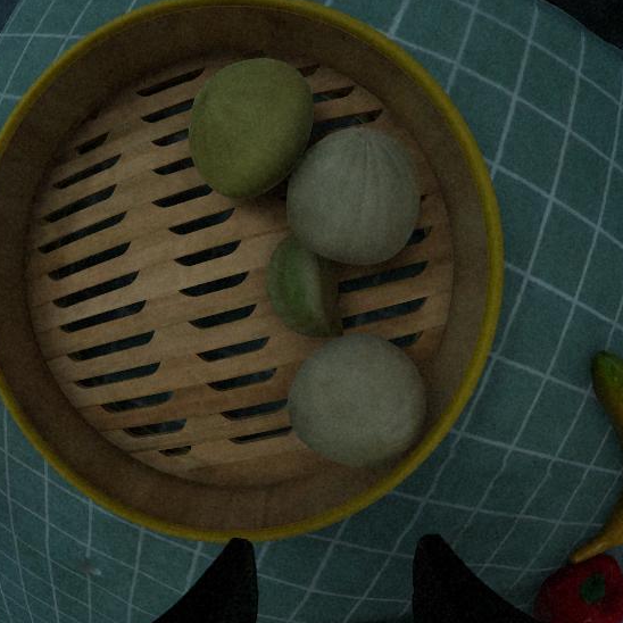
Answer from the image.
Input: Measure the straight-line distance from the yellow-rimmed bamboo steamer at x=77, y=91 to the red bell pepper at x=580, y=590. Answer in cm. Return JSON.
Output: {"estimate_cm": 42.8}
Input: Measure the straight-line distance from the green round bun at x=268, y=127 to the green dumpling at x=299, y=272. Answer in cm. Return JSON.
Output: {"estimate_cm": 5.3}
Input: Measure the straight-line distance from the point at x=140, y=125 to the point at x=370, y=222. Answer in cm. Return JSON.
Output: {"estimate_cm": 11.8}
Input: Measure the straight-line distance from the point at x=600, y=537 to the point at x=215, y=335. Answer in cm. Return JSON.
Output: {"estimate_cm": 31.4}
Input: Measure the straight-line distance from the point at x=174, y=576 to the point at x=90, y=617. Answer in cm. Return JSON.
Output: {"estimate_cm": 14.7}
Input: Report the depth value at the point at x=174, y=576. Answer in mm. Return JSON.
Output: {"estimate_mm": 206}
